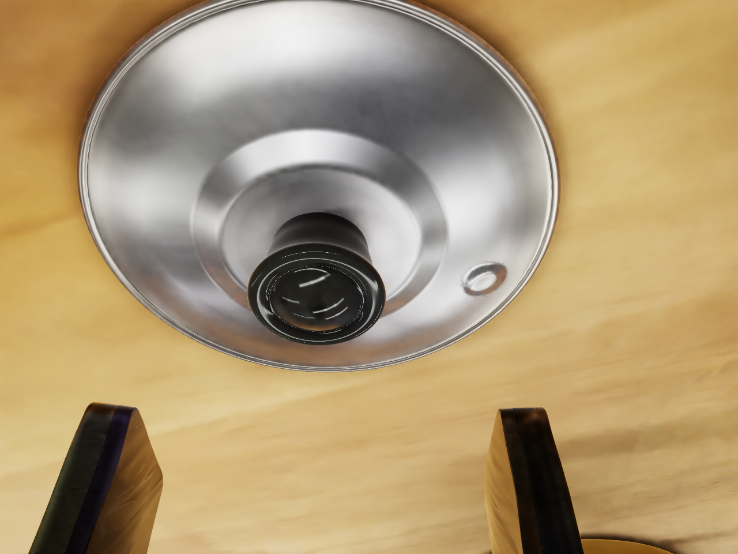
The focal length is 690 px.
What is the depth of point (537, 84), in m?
0.127
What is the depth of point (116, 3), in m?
0.117
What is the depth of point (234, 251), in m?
0.136
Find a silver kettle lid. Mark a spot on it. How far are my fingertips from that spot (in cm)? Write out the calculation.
Where the fingertips would meet: at (322, 423), depth ≈ 10.9 cm
Silver kettle lid: at (422, 219), depth ≈ 13.1 cm
Forward = object depth - fingertip depth = 13.1 - 10.9 = 2.2 cm
Right of the fingertips ≈ 1.8 cm
Down from the fingertips ≈ -3.4 cm
Distance = √(forward² + right² + down²) = √(2.2² + 1.8² + (-3.4)²) = 4.4 cm
